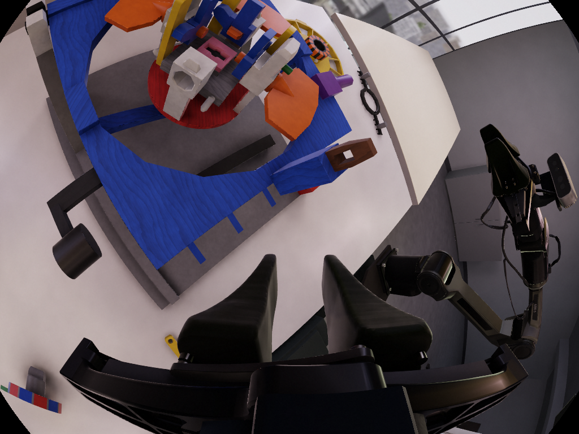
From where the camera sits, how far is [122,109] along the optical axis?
23.3 centimetres

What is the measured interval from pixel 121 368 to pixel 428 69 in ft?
6.15

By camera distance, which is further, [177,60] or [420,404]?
[177,60]

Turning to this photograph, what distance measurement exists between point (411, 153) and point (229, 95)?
721 millimetres

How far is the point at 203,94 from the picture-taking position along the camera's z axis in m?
0.16

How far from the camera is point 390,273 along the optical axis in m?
0.49

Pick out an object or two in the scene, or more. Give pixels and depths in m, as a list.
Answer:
- hub (176,88): 0.133 m

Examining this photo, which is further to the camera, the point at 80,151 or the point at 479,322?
the point at 479,322

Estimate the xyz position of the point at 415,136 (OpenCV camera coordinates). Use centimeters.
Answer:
(48.5, -31.1, 77.1)

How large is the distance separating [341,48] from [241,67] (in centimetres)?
58.4

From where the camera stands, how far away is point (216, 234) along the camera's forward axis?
0.31 metres

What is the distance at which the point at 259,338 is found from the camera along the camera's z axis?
54mm

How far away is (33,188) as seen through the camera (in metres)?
0.16

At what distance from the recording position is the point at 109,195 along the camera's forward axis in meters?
0.11

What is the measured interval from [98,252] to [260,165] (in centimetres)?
28.1

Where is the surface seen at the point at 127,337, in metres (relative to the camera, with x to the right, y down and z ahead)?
(-0.211, 0.157, 0.223)

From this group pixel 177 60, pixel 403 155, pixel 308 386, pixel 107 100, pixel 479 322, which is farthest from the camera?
pixel 403 155

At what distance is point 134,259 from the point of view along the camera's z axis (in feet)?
0.78
